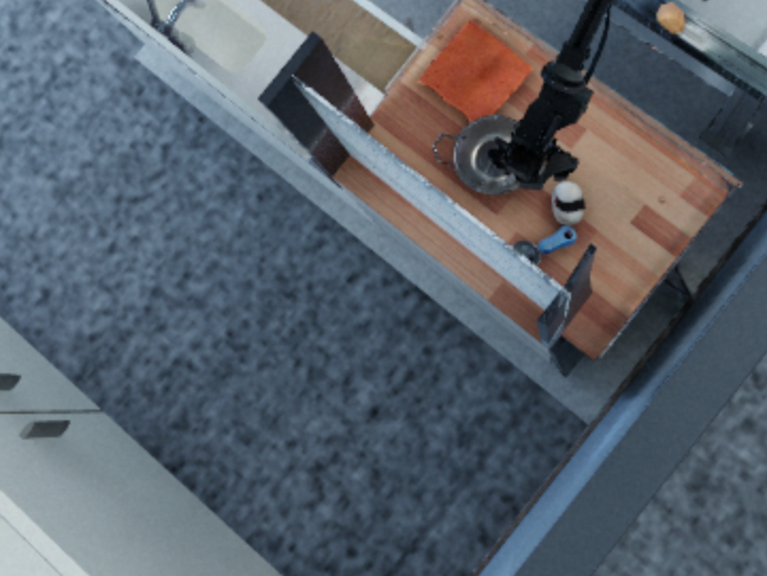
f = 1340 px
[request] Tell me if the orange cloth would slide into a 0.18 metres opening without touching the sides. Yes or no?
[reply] yes
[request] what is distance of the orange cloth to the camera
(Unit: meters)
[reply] 1.68
